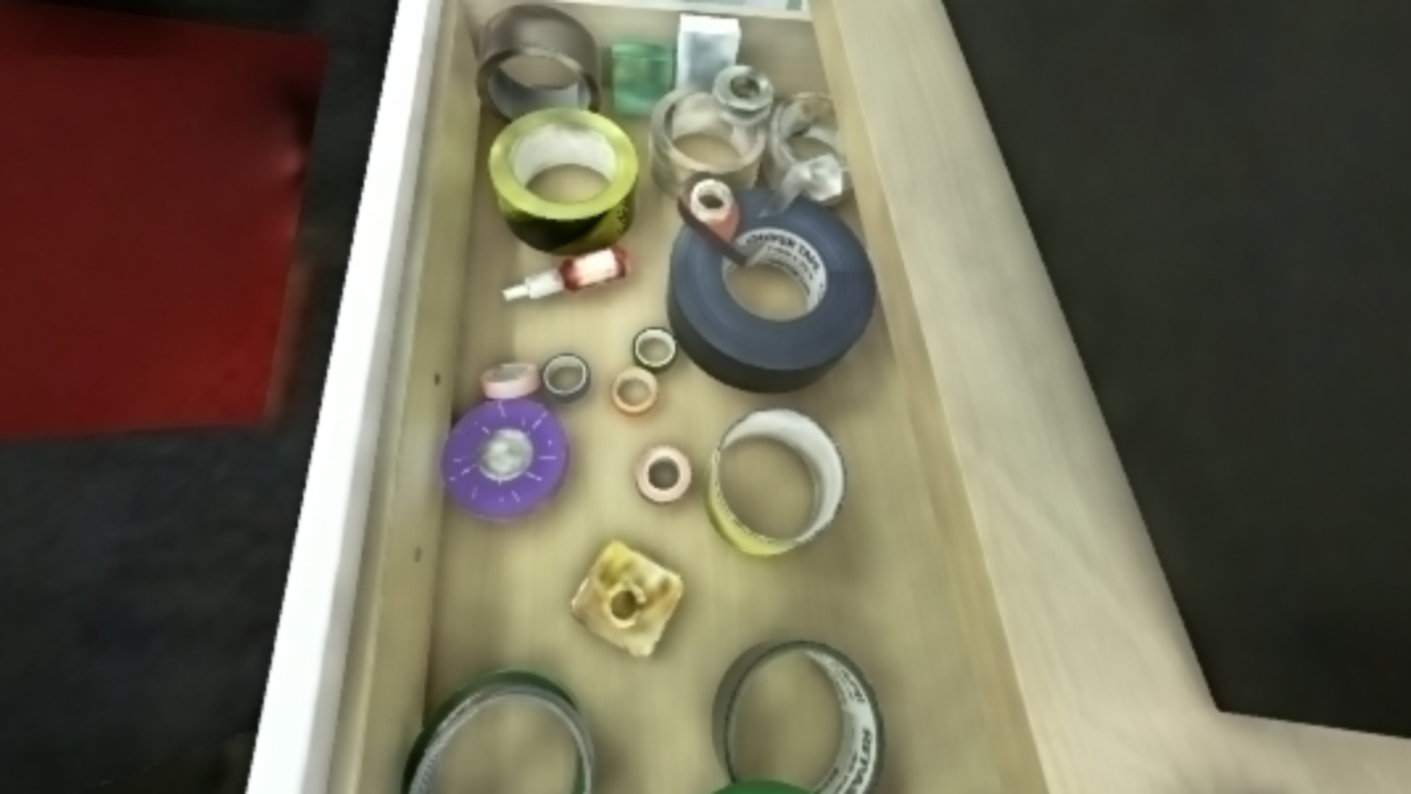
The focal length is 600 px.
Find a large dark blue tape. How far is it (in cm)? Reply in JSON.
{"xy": [816, 341], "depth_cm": 42.4}
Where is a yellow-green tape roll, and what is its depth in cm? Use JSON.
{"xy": [523, 217], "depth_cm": 43.9}
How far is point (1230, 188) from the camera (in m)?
0.24
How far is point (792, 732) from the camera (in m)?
0.36
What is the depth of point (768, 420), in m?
0.40
